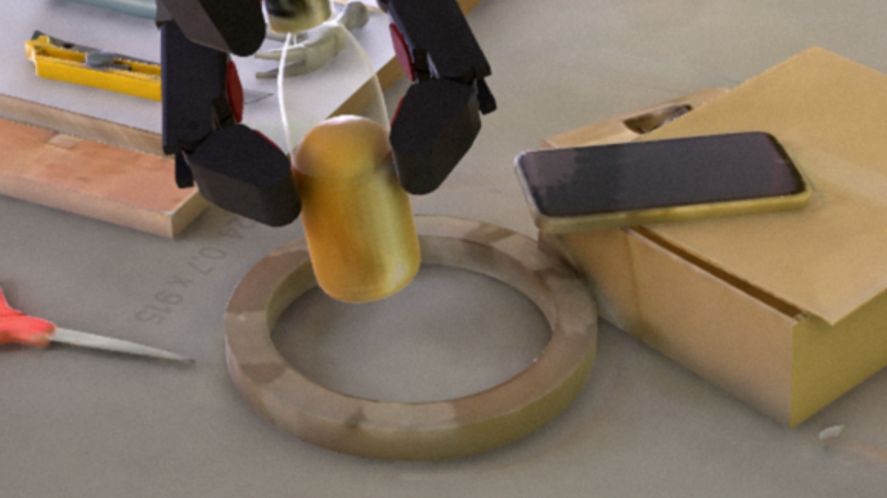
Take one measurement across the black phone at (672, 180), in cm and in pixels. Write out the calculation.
True size ≈ 16.6 cm
Opposite edges: (522, 194), (798, 169)
Apparent size = √((798 - 522)² + (194 - 169)²) = 277 px
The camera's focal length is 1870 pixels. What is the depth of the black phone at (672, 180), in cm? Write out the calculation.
Distance = focal length · true size / apparent size = 1870 · 16.6 / 277 = 112.1 cm
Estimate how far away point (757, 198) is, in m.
1.075
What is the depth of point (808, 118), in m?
1.175
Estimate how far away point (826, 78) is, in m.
1.222
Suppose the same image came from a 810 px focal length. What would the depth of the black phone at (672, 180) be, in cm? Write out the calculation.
Distance = focal length · true size / apparent size = 810 · 16.6 / 277 = 48.5 cm
